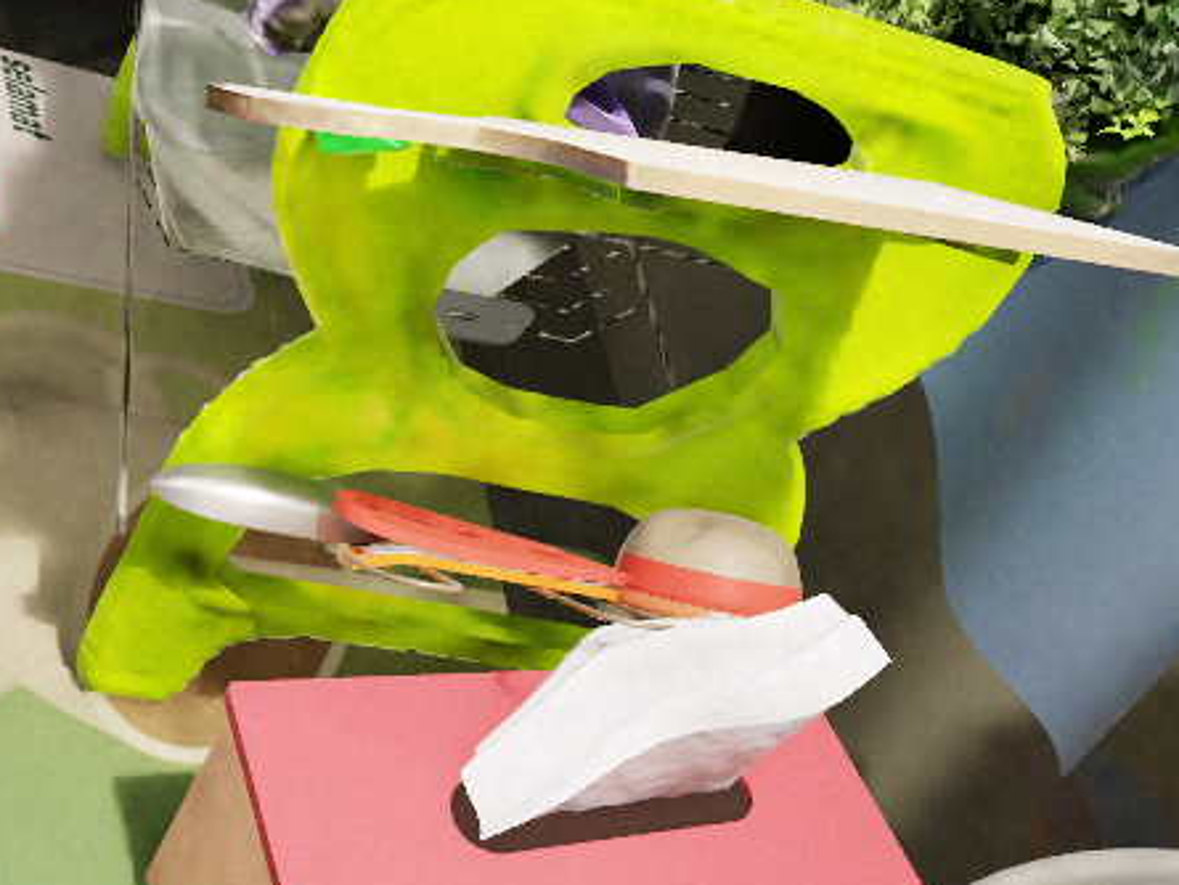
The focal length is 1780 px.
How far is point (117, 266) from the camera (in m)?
1.000
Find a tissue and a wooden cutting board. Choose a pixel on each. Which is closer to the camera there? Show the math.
Tissue: at (727, 695), depth ≈ 62.3 cm
Wooden cutting board: at (986, 229), depth ≈ 50.2 cm
Depths: 50.2 < 62.3
Closer: wooden cutting board
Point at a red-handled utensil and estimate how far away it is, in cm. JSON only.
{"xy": [274, 510], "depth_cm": 68.0}
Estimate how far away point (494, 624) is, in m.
0.791
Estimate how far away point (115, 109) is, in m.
1.048
